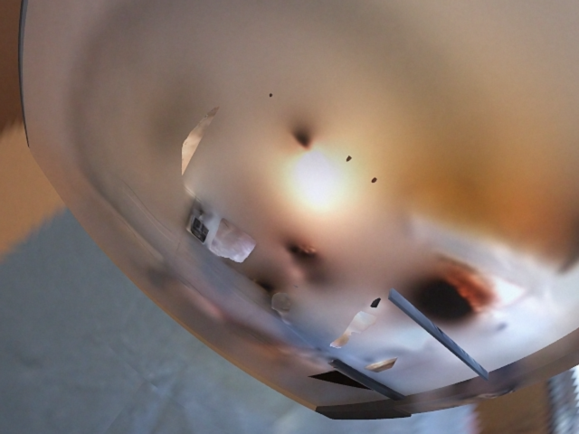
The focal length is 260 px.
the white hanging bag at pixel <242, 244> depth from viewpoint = 876mm
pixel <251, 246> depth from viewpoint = 865mm
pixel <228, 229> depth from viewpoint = 854mm
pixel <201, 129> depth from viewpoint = 691mm
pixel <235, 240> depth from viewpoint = 878mm
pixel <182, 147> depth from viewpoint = 755mm
